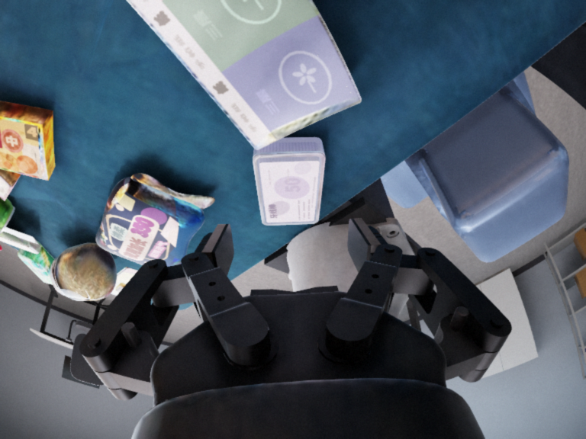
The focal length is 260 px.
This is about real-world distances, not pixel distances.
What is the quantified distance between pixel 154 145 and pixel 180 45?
119mm

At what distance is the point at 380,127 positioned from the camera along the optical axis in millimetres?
203

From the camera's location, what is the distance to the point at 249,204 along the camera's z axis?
275 mm

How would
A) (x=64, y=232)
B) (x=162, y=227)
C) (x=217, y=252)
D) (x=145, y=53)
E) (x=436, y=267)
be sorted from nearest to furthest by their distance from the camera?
(x=436, y=267)
(x=217, y=252)
(x=145, y=53)
(x=162, y=227)
(x=64, y=232)

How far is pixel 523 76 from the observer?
0.42 m

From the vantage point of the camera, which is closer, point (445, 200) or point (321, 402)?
point (321, 402)

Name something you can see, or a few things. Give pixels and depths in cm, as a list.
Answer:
- small plastic case (280, 184): 21.9 cm
- dark blue package (147, 235): 24.7 cm
- brown jar (85, 270): 27.5 cm

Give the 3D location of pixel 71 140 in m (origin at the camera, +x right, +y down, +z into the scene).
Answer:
(-0.219, -0.078, 0.184)

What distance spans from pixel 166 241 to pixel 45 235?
295 mm

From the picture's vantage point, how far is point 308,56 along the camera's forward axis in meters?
0.12

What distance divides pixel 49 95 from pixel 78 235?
244 mm

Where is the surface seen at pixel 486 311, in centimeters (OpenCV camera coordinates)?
(6.4, 3.0, 6.6)

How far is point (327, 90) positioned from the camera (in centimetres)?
13.7

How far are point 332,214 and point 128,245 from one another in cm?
24.1

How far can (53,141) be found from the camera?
0.577 feet

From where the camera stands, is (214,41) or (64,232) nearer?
(214,41)

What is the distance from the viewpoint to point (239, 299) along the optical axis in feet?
0.25

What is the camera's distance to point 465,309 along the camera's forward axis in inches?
2.72
